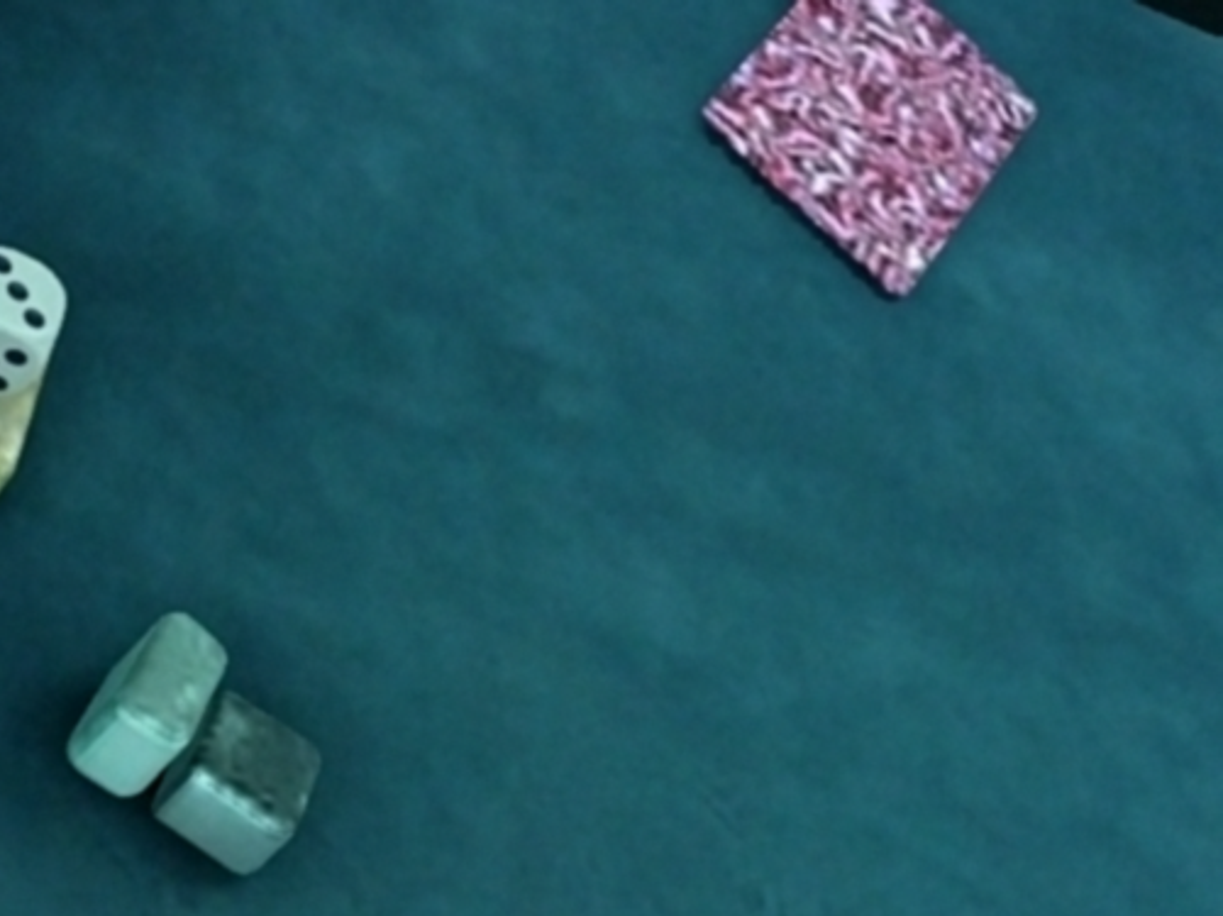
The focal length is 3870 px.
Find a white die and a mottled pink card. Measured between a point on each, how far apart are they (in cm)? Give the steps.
White die: at (6, 350), depth ≈ 63.2 cm
Mottled pink card: at (848, 84), depth ≈ 82.6 cm
Difference across the image ≈ 17.6 cm
Depth difference = 82.6 − 63.2 = 19.4 cm
Straight-line distance = √(difference across the image² + depth difference²) = √(17.6² + 19.4²) = 26.2 cm
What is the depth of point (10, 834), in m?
0.623
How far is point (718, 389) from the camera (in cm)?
76.2
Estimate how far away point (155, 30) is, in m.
0.729
